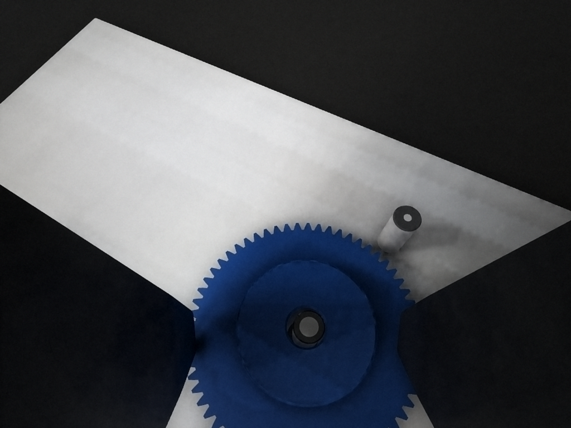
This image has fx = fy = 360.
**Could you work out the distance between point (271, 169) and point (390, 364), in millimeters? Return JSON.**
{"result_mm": 72}

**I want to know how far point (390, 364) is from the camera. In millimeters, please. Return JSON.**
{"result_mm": 90}

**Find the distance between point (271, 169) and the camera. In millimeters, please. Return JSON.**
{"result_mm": 125}

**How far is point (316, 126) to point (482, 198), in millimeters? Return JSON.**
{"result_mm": 62}

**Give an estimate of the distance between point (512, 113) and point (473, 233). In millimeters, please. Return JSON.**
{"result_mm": 62}

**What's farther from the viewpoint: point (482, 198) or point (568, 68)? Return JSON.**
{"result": "point (568, 68)"}

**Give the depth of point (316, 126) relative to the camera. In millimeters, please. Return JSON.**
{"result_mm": 133}

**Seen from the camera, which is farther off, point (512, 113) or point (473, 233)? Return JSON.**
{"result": "point (512, 113)"}

